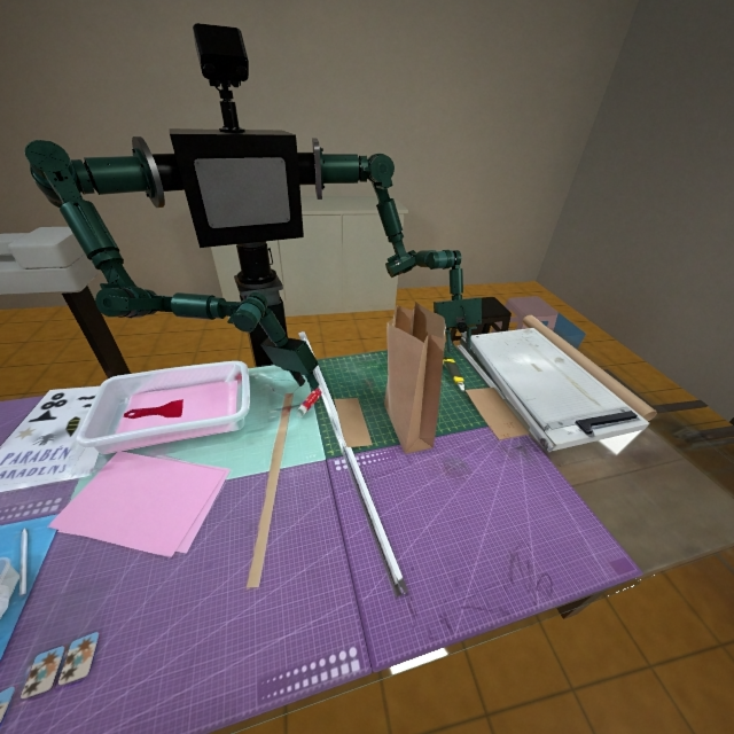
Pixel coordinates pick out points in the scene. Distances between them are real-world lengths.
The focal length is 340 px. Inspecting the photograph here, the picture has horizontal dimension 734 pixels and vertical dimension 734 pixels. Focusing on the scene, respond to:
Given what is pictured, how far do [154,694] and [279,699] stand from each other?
0.20m

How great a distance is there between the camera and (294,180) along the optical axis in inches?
39.93

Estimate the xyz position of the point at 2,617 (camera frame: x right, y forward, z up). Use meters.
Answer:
(-0.664, 0.619, -0.457)

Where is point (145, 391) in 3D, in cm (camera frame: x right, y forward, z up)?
(-70.0, 107.0, -7.8)

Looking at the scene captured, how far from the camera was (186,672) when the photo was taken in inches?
22.44

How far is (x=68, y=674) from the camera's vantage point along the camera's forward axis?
0.56 m

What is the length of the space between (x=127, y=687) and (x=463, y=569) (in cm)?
62.3

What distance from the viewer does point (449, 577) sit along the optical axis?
70.0cm

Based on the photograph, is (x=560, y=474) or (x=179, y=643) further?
(x=560, y=474)

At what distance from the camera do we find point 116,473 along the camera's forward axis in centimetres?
85.5

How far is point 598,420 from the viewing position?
99.6 cm

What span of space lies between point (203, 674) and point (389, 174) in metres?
1.26

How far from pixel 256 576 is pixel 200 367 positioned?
654mm

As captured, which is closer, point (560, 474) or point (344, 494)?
point (344, 494)

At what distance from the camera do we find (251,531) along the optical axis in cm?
75.7

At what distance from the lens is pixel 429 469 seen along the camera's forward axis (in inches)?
35.55

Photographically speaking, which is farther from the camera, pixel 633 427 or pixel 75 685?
pixel 633 427

